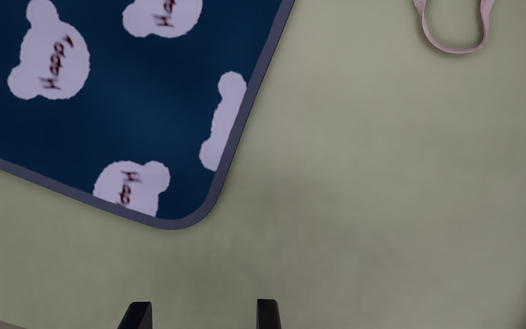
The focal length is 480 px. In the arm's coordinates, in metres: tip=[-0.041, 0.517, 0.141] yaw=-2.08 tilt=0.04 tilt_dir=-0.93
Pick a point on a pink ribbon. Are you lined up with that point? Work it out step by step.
Pink ribbon: pixel (486, 4)
Going straight down, the gripper lands at: (221, 198)
Gap right in the picture ≈ 0.203 m
Gap up in the picture ≈ 0.156 m
Picture right, in the arm's axes = (cos(yaw), sin(yaw)) = (cos(-2.08), sin(-2.08)) = (-0.487, -0.873)
Picture up, in the arm's axes = (-sin(yaw), cos(yaw)) = (0.873, -0.487)
Move = gap right × picture right + gap up × picture up = 0.203 × (-0.487, -0.873) + 0.156 × (0.873, -0.487) = (0.037, -0.253) m
Target = tip + move = (-0.041, 0.517) + (0.037, -0.253) = (-0.004, 0.264) m
Length of the move = √(0.037² + (-0.253)²) = 0.256 m
Lined up (within 0.02 m)? 0.256 ≥ 0.02, so no
